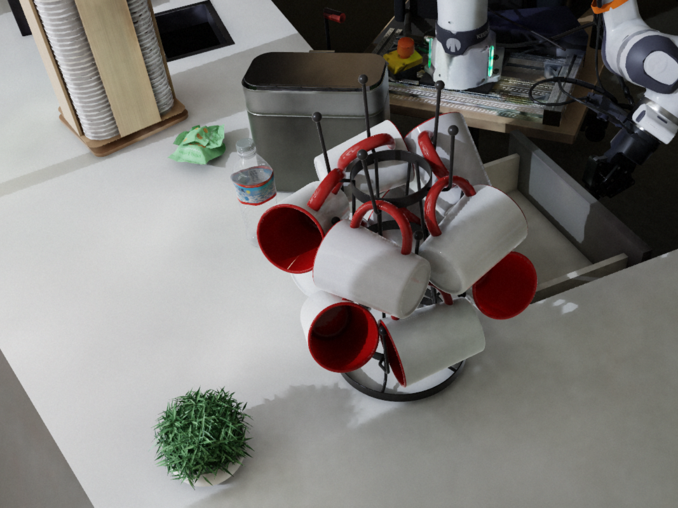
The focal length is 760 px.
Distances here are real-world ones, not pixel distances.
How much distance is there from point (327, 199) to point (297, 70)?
1.476 ft

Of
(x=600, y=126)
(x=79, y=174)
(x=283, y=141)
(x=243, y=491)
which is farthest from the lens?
(x=600, y=126)

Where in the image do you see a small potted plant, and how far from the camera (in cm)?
(188, 444), 90.7 cm

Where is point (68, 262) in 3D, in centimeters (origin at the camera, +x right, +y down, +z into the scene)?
(-47.0, 1.5, 131.3)

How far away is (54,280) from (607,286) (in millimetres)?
899

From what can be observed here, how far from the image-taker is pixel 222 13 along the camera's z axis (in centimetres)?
199.6

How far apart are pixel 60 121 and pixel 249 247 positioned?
650 mm

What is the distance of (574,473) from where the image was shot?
941mm

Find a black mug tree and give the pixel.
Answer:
[356,193]

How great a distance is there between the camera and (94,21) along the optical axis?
1.392 metres

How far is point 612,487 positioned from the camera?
923mm

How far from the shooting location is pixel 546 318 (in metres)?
1.128

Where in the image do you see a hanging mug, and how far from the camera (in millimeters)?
(346, 322), 1028 millimeters

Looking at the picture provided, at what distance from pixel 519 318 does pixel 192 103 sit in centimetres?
90.8

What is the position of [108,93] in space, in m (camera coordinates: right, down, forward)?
(-0.452, -0.316, 1.481)

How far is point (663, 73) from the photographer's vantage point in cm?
132.6

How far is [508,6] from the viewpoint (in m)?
2.027

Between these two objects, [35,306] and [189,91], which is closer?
[35,306]

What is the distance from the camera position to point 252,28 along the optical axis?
191.7 centimetres

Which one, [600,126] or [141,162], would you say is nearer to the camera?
[141,162]
